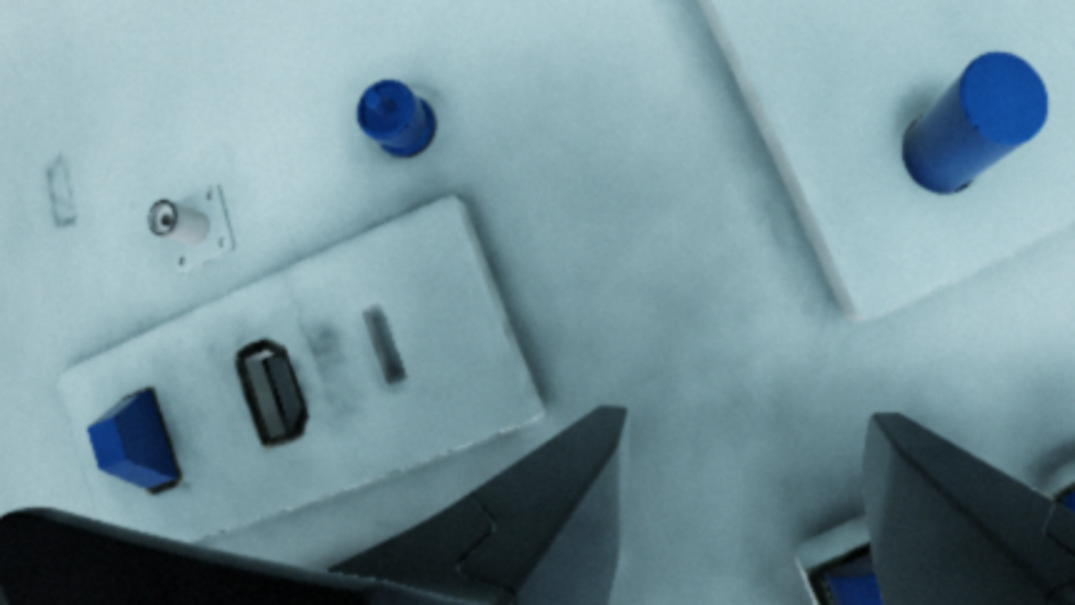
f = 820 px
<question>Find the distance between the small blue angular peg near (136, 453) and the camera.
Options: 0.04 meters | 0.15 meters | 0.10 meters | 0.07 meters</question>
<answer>0.15 meters</answer>
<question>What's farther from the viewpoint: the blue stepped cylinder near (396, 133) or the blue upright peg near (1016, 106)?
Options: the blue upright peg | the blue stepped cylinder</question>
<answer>the blue stepped cylinder</answer>
